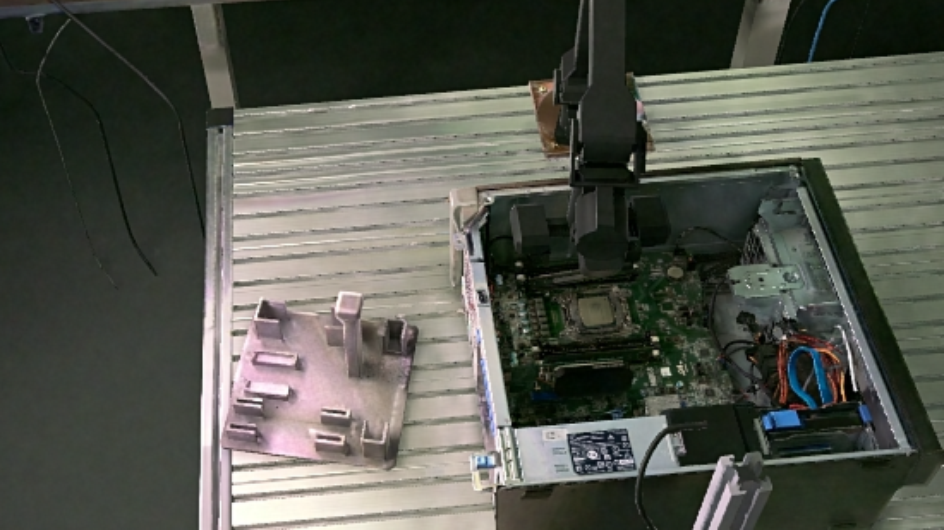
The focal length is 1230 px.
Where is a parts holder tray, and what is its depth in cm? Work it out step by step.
Pixel: (326, 376)
Endpoints: (238, 361), (408, 390)
Size in the image = √((408 − 238)² + (390 − 361)²) = 172 px
Real size ≈ 21.9 cm
Depth = focal length × real size / size in the image = 1230 × 21.9 / 172 = 156.6 cm
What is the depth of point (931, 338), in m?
1.551
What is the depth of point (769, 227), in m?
1.535
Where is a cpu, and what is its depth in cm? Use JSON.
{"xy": [601, 318], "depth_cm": 155.3}
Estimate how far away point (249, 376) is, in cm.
154.4
